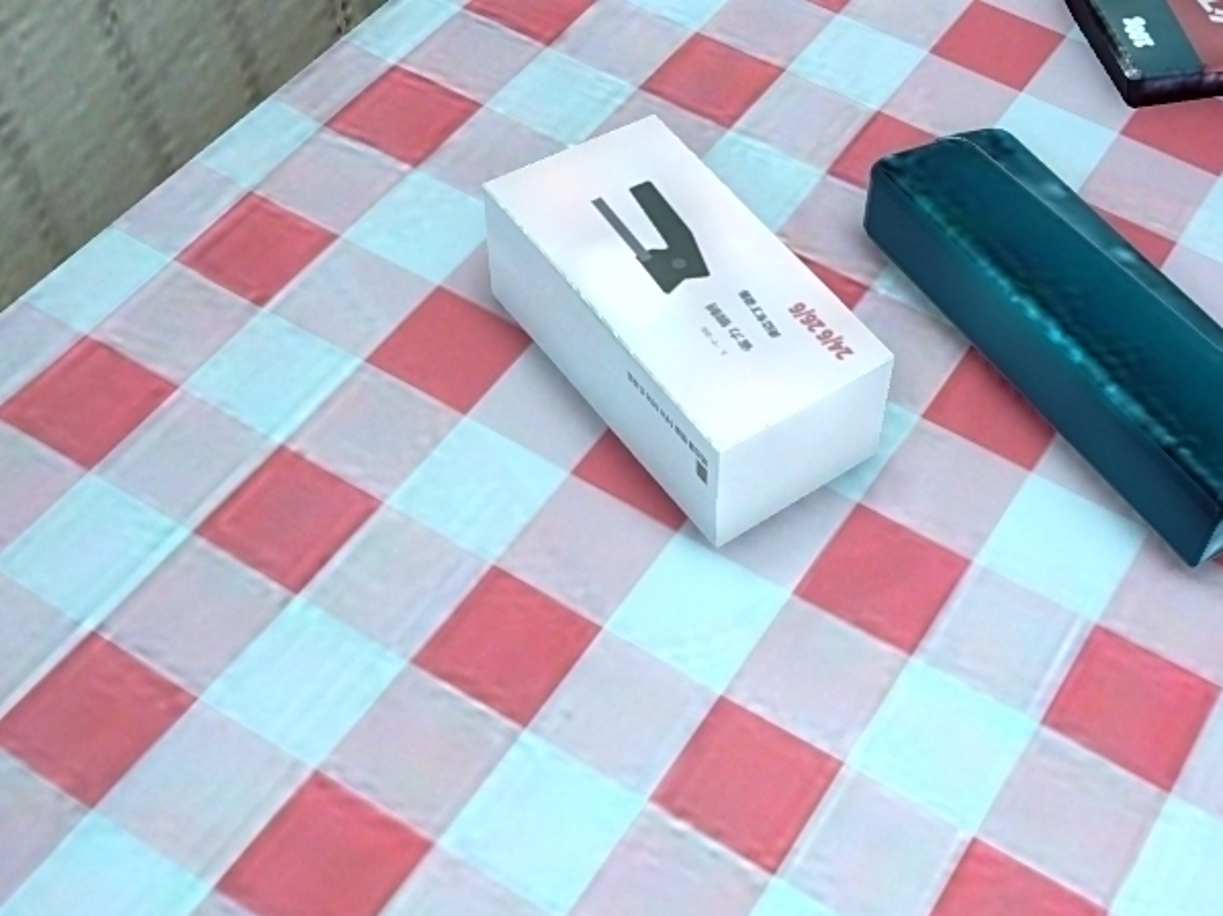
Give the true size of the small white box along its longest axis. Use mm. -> 134 millimeters
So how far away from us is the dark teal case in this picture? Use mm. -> 465 millimeters
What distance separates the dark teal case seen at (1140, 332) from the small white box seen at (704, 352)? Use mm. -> 136 millimeters
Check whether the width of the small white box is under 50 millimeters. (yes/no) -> No
